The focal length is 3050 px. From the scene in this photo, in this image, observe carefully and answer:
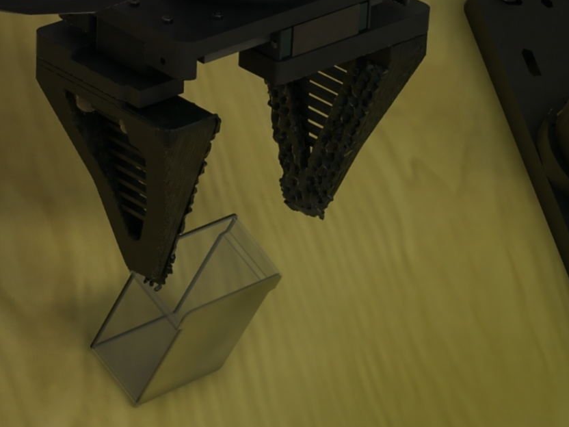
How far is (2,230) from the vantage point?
1.080m

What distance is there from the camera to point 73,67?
967mm

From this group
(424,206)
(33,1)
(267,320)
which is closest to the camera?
(33,1)

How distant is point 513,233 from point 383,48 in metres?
0.201

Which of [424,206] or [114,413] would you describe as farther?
[424,206]

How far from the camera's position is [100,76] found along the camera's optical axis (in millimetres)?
958

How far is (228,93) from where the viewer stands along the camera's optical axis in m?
1.173

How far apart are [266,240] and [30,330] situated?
0.374 ft

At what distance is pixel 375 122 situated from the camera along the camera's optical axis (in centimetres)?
102.7

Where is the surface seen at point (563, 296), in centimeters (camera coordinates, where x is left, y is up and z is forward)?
(-10.7, -3.2, 117.3)

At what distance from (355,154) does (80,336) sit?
0.386 feet

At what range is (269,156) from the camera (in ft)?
3.803

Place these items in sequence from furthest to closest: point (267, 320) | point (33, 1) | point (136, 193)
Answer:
point (267, 320) → point (136, 193) → point (33, 1)

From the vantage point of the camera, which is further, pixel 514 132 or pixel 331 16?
pixel 514 132

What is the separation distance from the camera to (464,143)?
1.208 m

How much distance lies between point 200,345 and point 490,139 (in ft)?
0.713

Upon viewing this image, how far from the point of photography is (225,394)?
42.19 inches

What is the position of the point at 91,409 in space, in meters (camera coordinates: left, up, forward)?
(0.066, -0.067, 1.043)

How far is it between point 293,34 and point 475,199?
0.241 meters

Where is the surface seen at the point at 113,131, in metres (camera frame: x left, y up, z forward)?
(0.056, 0.027, 0.992)

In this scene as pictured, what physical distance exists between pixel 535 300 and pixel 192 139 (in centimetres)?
25.4

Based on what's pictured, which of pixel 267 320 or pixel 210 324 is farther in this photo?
pixel 267 320

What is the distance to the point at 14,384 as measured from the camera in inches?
40.81
